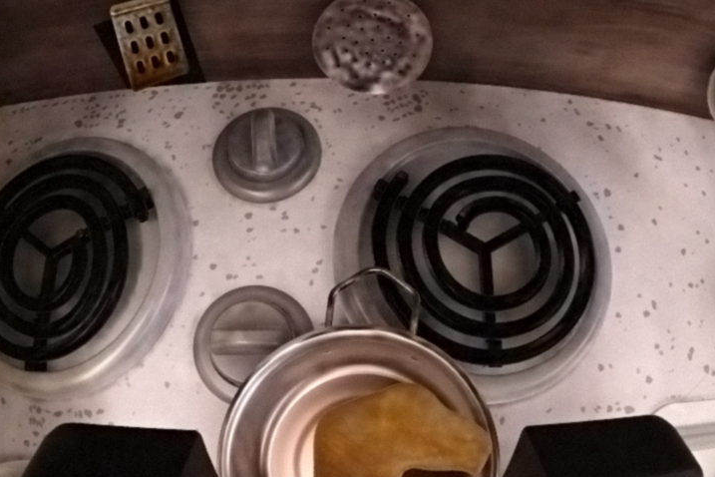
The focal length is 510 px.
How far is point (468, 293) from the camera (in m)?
0.20
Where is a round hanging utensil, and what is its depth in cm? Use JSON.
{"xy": [355, 3], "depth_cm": 18.9}
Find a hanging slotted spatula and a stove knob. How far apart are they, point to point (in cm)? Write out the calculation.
Hanging slotted spatula: at (122, 14), depth ≈ 17.9 cm
Stove knob: at (274, 156), depth ≈ 22.2 cm
Gap across the image ≈ 8.6 cm
Depth gap = 22.2 - 17.9 = 4.3 cm
Straight-line distance = √(gap across the image² + depth gap²) = √(8.6² + 4.3²) = 9.6 cm
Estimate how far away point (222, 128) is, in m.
0.24
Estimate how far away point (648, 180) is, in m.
0.24
